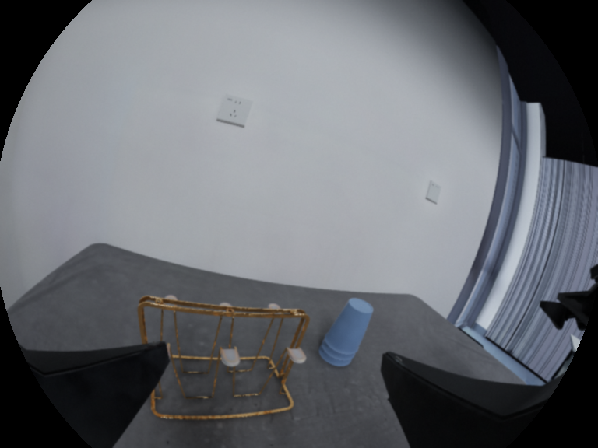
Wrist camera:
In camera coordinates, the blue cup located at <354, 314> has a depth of 14.9 inches.
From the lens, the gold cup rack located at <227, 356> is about 7.6 inches away.
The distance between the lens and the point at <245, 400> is 9.9 inches.
